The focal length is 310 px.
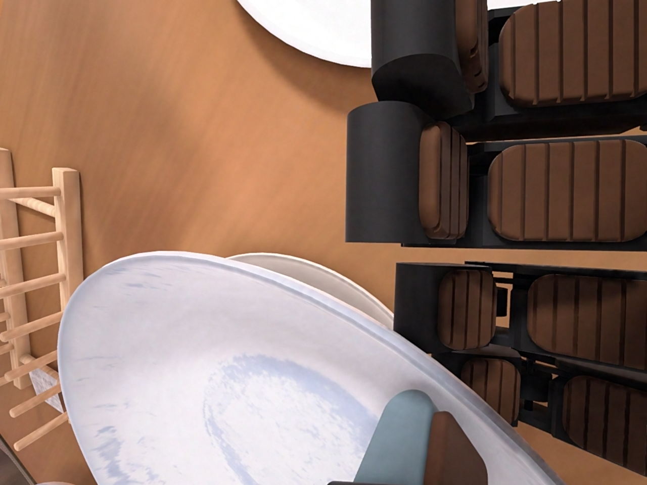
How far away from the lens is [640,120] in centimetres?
6.0

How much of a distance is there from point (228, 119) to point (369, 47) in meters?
0.10

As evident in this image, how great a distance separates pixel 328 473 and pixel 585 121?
13.8 centimetres

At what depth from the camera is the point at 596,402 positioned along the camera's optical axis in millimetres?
76

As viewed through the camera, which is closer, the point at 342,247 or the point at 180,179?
the point at 342,247

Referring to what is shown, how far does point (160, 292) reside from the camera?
109mm

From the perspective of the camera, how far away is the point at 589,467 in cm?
17.1

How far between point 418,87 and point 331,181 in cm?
14.7

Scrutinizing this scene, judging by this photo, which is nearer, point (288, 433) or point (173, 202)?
point (288, 433)

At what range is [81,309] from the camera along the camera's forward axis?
0.367 ft

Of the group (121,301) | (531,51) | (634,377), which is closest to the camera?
(531,51)

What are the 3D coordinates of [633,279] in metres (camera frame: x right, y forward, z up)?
(0.064, 0.065, -0.008)

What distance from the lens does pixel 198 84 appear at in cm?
21.4

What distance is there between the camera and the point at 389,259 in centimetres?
18.9

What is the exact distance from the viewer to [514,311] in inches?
3.10

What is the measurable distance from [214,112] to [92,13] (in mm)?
132

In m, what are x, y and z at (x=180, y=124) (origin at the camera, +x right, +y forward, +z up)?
(-0.103, 0.227, 0.085)
